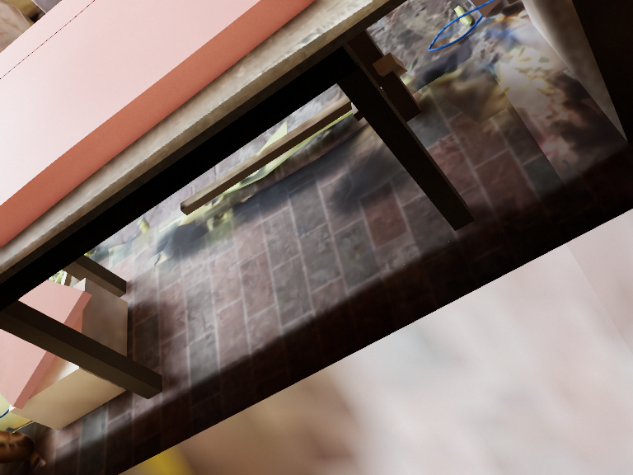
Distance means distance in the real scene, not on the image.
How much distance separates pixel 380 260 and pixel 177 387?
29.73 inches

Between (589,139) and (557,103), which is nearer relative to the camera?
(589,139)

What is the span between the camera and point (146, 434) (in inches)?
81.59

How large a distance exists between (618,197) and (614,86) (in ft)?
0.869

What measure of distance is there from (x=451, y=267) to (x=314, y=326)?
0.428m

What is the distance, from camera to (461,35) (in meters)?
2.248

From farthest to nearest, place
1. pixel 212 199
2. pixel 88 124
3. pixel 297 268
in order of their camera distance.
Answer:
pixel 212 199 > pixel 297 268 > pixel 88 124

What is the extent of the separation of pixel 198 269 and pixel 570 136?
1281 millimetres

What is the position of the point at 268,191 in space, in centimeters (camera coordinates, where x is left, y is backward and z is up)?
(17.0, -238.7, 16.1)

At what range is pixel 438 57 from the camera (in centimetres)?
225.0

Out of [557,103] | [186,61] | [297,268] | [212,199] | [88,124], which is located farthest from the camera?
[212,199]

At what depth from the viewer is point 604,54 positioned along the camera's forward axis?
147.3 centimetres

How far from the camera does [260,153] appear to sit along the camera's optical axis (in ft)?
7.811

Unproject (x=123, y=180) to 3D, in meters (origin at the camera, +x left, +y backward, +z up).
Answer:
(0.417, -1.458, 0.124)

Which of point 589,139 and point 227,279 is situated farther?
point 227,279

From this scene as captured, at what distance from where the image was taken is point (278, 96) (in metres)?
1.393

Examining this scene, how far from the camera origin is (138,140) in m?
1.514

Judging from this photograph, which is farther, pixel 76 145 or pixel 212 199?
pixel 212 199

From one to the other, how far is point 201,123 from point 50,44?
815mm

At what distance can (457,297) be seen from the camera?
172.2cm

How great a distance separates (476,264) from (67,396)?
1361 mm

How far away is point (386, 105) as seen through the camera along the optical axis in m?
1.489

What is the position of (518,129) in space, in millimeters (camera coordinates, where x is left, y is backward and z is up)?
(-566, -1900, 302)
